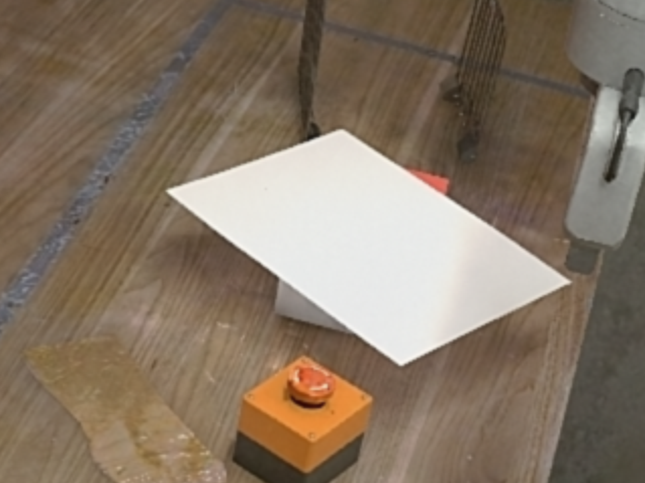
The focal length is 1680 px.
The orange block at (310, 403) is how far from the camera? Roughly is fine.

1.2 metres.

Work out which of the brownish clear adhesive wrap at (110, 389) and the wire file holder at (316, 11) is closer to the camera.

The brownish clear adhesive wrap.

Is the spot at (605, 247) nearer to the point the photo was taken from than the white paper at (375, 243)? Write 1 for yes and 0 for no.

1

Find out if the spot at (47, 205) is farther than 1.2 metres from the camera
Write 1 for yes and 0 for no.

1

